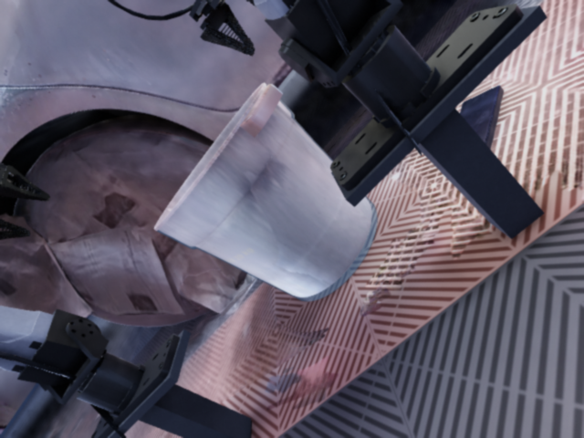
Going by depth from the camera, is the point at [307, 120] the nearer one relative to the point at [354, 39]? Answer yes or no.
no
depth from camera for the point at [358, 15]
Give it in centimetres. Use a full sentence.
The point at [358, 15] lies at roughly 27.8 cm from the camera.
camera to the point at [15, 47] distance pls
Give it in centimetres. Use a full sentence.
Relative to the camera, the point at [15, 47] sits at a depth of 65.5 cm.
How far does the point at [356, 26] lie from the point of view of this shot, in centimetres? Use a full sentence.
The point at [356, 26] sits 28.5 cm from the camera.
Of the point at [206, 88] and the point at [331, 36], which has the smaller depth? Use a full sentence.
Out of the point at [206, 88] and the point at [331, 36], closest to the camera is the point at [331, 36].
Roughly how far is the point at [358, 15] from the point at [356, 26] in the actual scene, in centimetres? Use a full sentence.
The Euclidean distance from the point at [358, 15] to the point at [356, 26] measures 0.9 cm.
